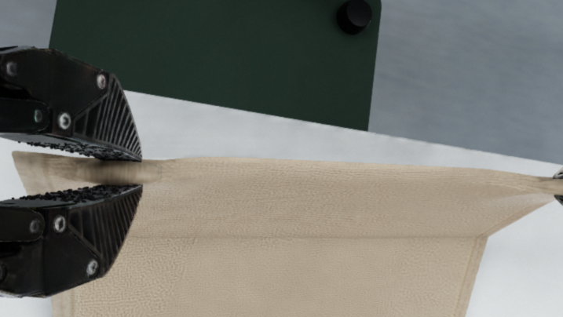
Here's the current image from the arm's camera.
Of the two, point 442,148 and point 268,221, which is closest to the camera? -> point 268,221
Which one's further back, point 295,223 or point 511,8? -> point 511,8
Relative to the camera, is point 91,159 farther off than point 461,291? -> no
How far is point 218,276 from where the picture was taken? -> 320 mm
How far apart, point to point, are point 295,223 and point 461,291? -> 190 mm
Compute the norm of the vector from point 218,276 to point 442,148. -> 243 mm
